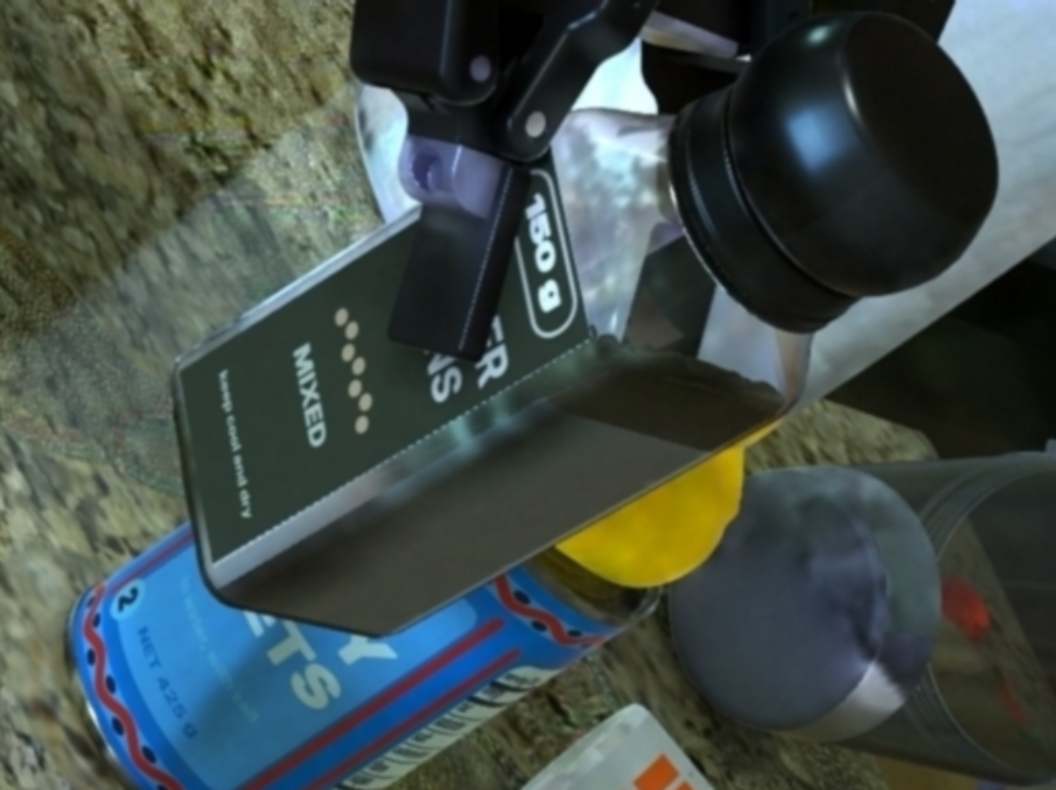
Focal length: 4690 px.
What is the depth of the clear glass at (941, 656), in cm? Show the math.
Actual span ≈ 9.4 cm
Endpoints: (920, 461), (954, 773)
Apparent span = √((954 - 920)² + (773 - 461)²) = 314 px
Depth = focal length · actual span / apparent span = 4690 · 9.4 / 314 = 140.4 cm
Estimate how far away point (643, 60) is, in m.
0.919
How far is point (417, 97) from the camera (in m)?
0.857
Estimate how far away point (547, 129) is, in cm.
86.3
